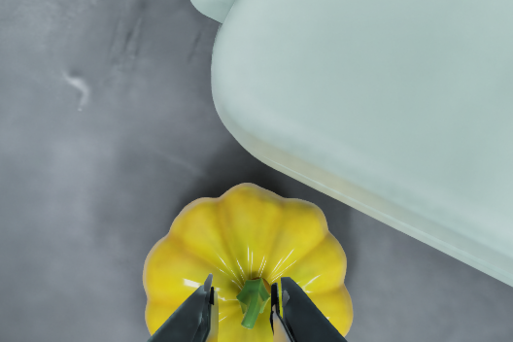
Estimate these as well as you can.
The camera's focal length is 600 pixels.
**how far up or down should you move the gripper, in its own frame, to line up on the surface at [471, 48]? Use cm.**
Go 3.7 centimeters up.

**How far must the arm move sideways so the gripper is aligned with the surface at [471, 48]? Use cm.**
It comes to 7.5 centimeters right.

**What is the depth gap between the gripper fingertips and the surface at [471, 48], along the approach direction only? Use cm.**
Still 9.0 centimeters.

